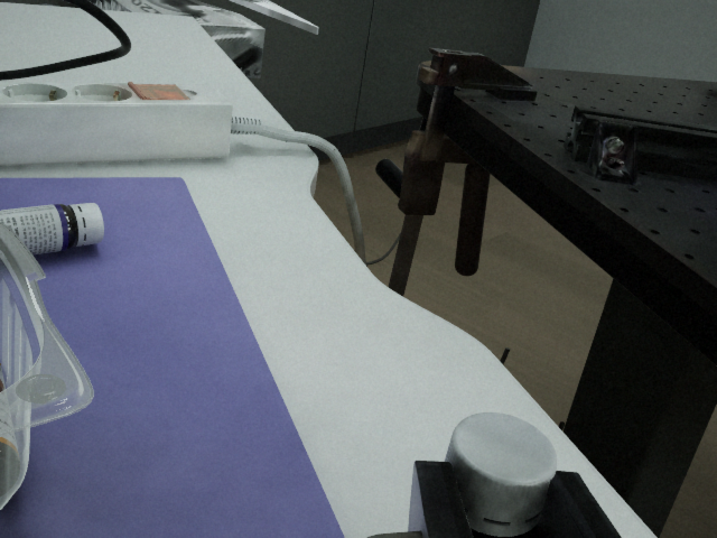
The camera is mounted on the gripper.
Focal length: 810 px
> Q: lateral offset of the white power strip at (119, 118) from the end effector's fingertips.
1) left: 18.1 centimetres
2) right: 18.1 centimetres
1
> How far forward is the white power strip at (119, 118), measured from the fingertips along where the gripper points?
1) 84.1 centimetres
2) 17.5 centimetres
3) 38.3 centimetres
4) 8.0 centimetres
3
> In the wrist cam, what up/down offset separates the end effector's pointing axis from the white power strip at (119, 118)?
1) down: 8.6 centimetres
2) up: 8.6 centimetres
2
